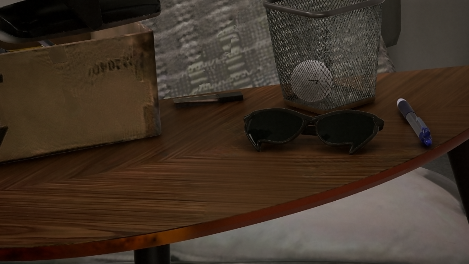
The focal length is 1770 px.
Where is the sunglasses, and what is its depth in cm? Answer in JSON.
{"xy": [335, 123], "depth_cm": 166.0}
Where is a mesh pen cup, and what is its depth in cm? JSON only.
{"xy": [329, 103], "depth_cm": 176.0}
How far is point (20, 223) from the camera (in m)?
1.527
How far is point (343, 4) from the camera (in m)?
2.822
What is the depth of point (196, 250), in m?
2.199
